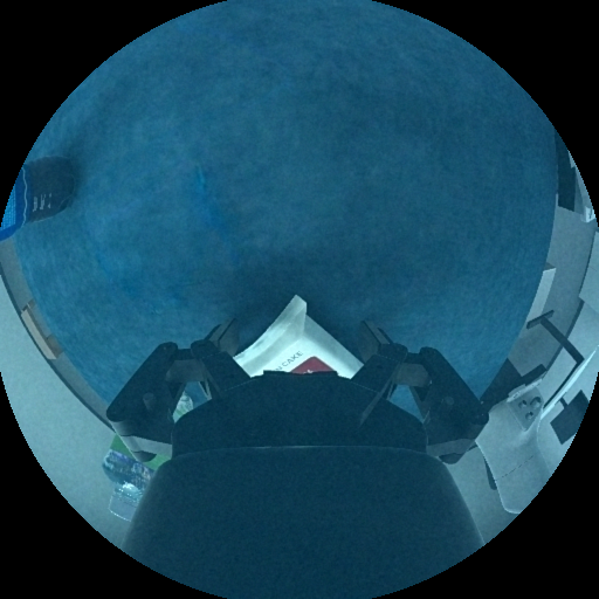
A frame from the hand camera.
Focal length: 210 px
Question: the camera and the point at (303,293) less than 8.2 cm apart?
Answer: Nope

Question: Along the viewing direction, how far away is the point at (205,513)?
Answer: 1.4 cm

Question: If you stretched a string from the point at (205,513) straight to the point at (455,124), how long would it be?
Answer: 18.8 cm

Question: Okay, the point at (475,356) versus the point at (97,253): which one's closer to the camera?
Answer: The point at (97,253)

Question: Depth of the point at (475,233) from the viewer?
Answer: 11.4 cm

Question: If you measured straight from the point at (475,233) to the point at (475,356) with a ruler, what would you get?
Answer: 15.4 cm

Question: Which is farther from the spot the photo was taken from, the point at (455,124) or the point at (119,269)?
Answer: The point at (119,269)

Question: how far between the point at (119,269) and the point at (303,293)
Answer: 15.0 cm

